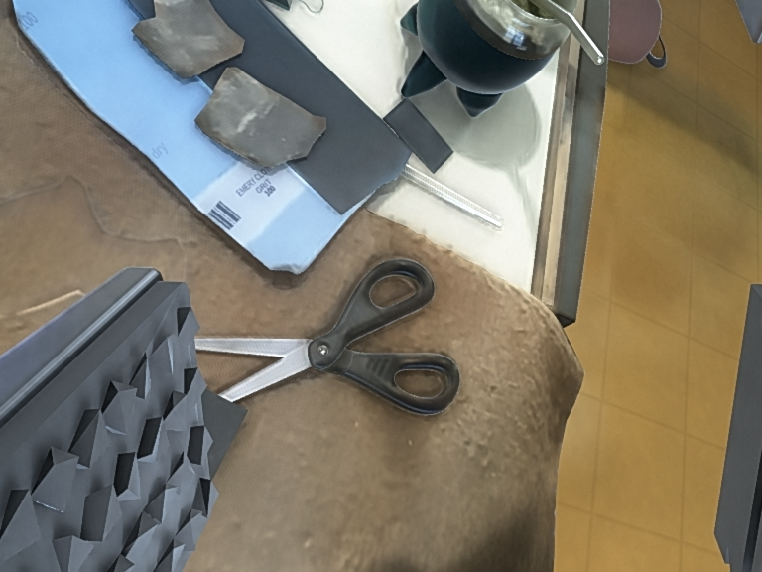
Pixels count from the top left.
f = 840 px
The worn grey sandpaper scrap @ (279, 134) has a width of 6.3 cm.
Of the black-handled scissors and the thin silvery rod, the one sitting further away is the thin silvery rod.
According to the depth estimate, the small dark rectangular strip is 57.6 cm from the camera.
